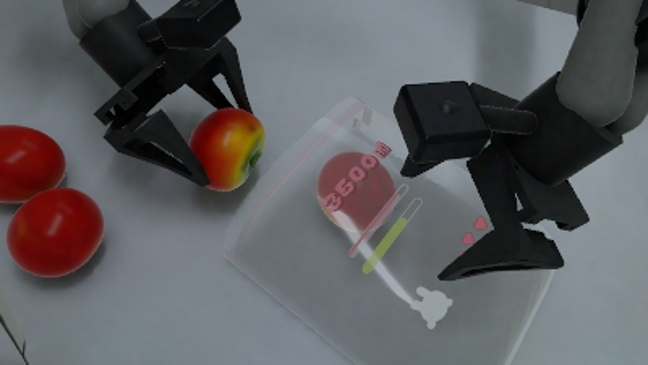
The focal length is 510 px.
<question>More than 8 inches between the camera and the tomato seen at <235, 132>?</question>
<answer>Yes</answer>
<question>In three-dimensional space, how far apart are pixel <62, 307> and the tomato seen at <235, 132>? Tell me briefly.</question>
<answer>approx 7.7 inches</answer>
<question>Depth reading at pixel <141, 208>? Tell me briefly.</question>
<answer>18.1 inches or so.</answer>
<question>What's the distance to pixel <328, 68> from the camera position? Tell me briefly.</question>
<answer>The camera is 23.3 inches from pixel <328, 68>.</answer>
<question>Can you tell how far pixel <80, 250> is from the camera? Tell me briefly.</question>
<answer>It's about 15.2 inches away.</answer>
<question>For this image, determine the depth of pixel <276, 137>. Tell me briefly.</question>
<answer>Its depth is about 20.7 inches.</answer>
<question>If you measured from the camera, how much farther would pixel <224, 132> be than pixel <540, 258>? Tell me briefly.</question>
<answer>Around 3.7 inches, I think.</answer>
